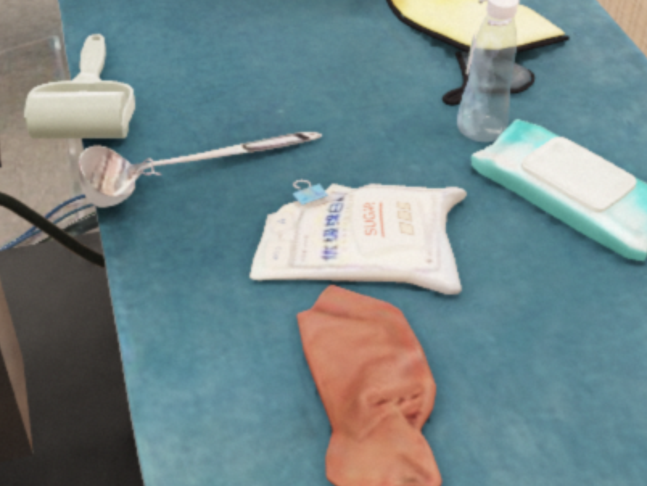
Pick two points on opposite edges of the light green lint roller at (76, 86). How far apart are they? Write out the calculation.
Real size ~ 10.6 cm
Edge pixels: (38, 86), (130, 86)
Size in pixels = 130 - 38 = 92 px
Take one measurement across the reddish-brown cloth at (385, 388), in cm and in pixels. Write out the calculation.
Real size ~ 10.2 cm
Edge pixels: (322, 400), (434, 379)
Size in pixels = sqrt((434 - 322)**2 + (400 - 379)**2) = 114 px
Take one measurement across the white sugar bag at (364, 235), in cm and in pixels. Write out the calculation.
Real size ~ 18.9 cm
Edge pixels: (264, 230), (448, 240)
Size in pixels = sqrt((448 - 264)**2 + (240 - 230)**2) = 184 px
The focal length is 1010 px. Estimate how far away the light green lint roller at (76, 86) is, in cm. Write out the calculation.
Depth = focal length * real size / size in pixels = 1010 * 10.6 / 92 = 116.4 cm
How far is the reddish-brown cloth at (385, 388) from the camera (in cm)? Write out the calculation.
Depth = focal length * real size / size in pixels = 1010 * 10.2 / 114 = 90.4 cm
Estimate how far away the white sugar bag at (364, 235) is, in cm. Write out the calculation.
Depth = focal length * real size / size in pixels = 1010 * 18.9 / 184 = 103.7 cm
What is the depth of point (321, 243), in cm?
101.9
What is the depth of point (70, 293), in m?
1.596
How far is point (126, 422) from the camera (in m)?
1.426
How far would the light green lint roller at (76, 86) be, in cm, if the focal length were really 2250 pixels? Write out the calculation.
Depth = focal length * real size / size in pixels = 2250 * 10.6 / 92 = 259.2 cm
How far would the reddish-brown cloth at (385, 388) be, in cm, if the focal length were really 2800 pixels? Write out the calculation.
Depth = focal length * real size / size in pixels = 2800 * 10.2 / 114 = 250.5 cm
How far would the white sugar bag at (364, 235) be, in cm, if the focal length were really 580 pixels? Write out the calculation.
Depth = focal length * real size / size in pixels = 580 * 18.9 / 184 = 59.6 cm
